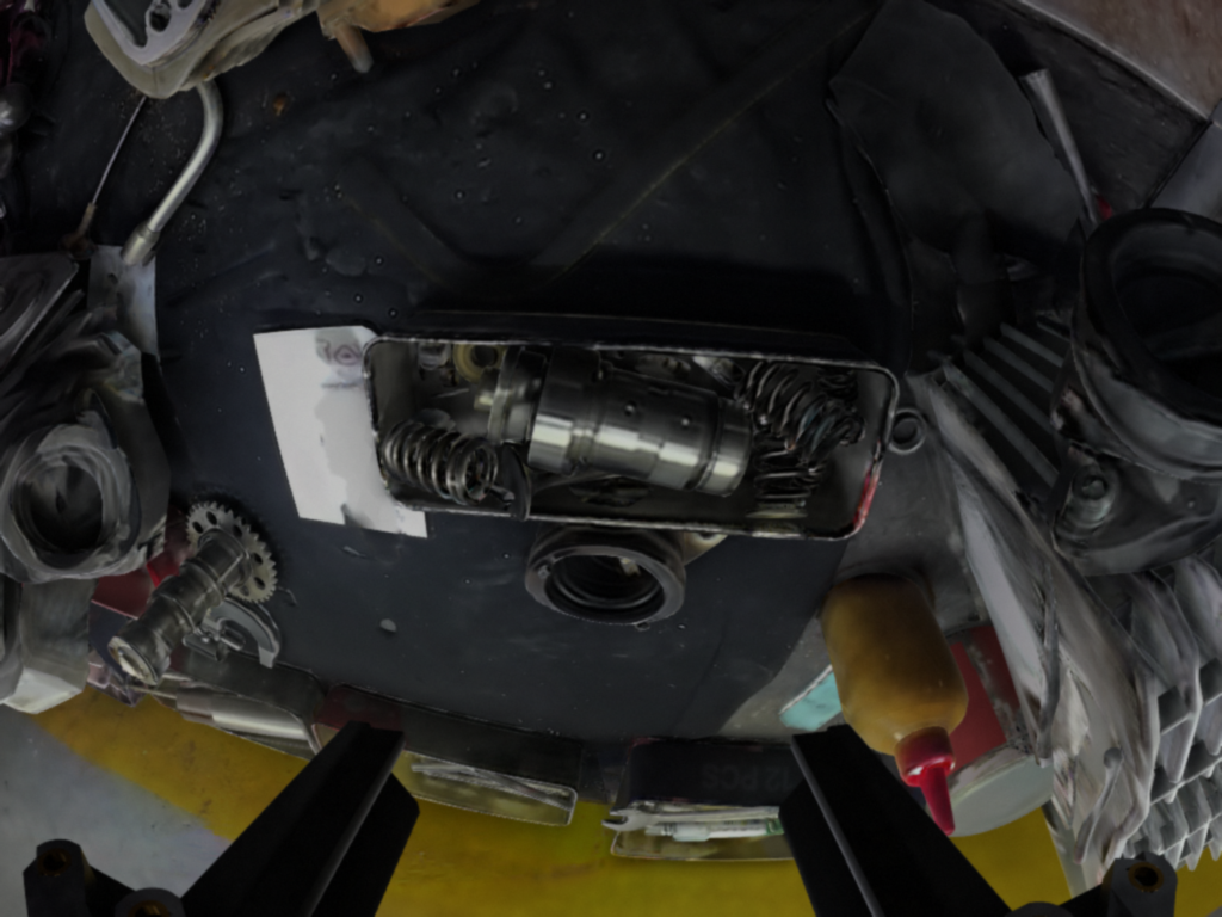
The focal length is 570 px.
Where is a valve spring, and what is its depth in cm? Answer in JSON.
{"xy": [454, 439], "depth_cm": 17.5}
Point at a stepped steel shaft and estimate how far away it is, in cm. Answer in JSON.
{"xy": [579, 405], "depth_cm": 16.5}
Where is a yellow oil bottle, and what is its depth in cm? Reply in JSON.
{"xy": [918, 664], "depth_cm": 18.9}
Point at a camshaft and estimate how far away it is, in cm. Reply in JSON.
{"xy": [168, 621], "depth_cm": 19.8}
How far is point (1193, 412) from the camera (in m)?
0.051
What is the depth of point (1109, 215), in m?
0.145
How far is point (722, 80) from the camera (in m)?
0.153
